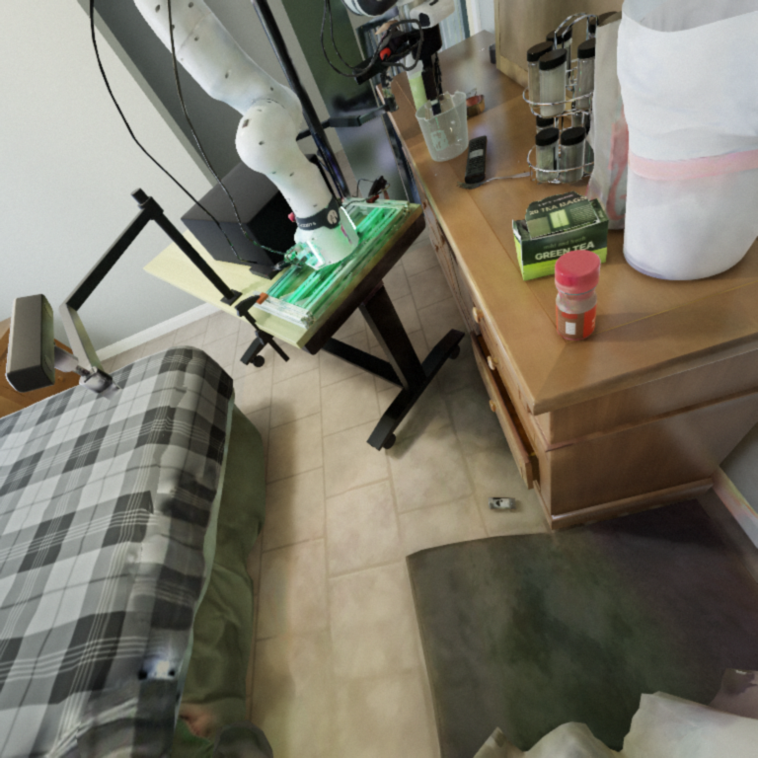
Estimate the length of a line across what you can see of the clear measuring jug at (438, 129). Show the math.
Actual span ≈ 11.8 cm
Edge pixels: (423, 135), (466, 119)
Apparent span = √((466 − 423)² + (135 − 119)²) = 46 px
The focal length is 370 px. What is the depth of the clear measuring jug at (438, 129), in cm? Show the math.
Distance from the camera = focal length × actual span / apparent span = 370 × 11.8 / 46 = 94.9 cm
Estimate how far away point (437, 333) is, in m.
1.891
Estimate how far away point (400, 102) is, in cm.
144.9
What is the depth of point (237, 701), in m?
1.204
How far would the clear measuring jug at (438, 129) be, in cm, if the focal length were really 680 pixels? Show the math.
Distance from the camera = focal length × actual span / apparent span = 680 × 11.8 / 46 = 174.4 cm
